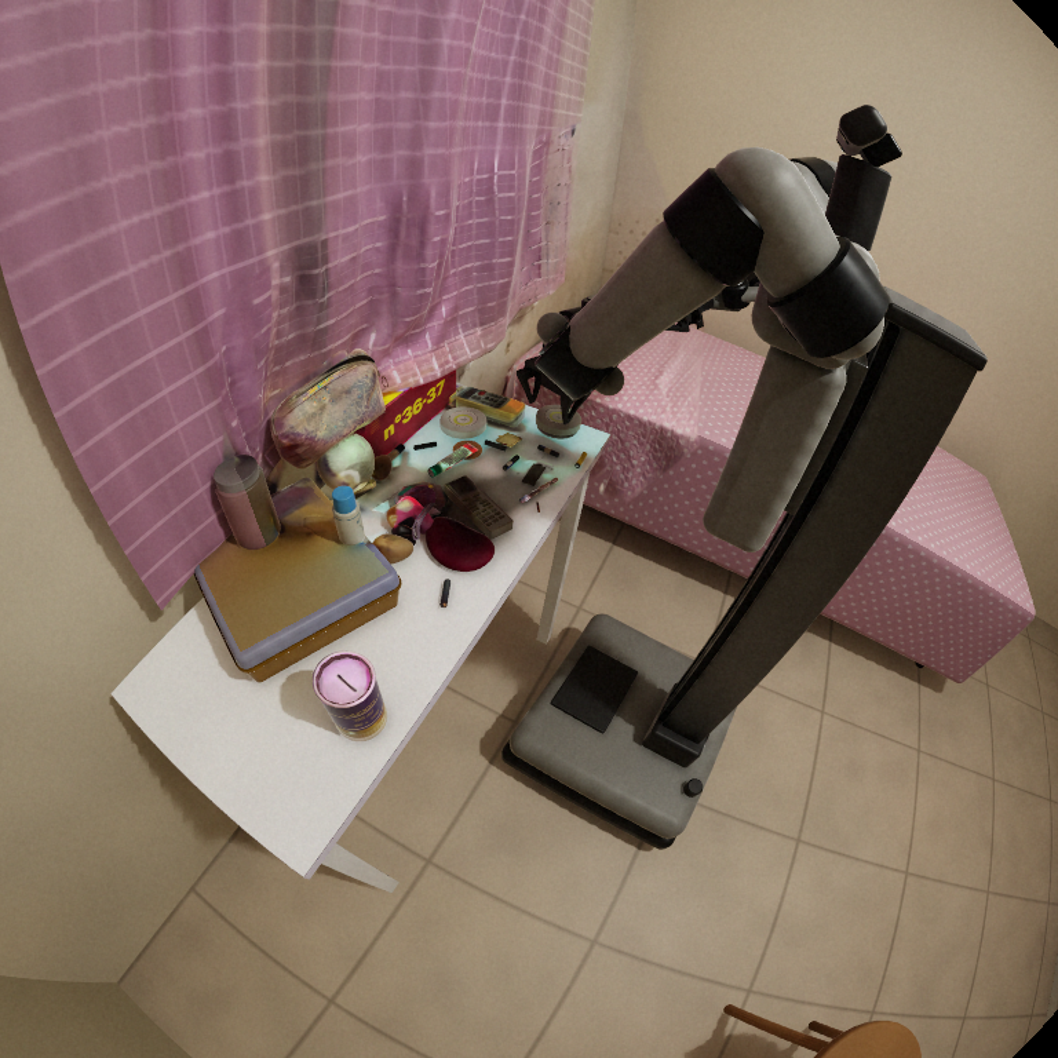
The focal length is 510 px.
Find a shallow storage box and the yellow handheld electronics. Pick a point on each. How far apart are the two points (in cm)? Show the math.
Shallow storage box: pixel (288, 653), depth: about 58.0 cm
Yellow handheld electronics: pixel (504, 408), depth: about 98.8 cm
Offset in the image plane: about 47.9 cm
Depth offset = 98.8 - 58.0 = 40.8 cm
Total distance = sqrt(offset in the image plane^2 + depth offset^2) = sqrt(47.9^2 + 40.8^2) = 62.9 cm
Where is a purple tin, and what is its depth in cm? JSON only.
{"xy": [362, 715], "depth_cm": 50.2}
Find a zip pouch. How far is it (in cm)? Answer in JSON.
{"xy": [358, 404], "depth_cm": 73.4}
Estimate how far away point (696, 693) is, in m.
0.902
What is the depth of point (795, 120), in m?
1.162
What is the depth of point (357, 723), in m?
0.510
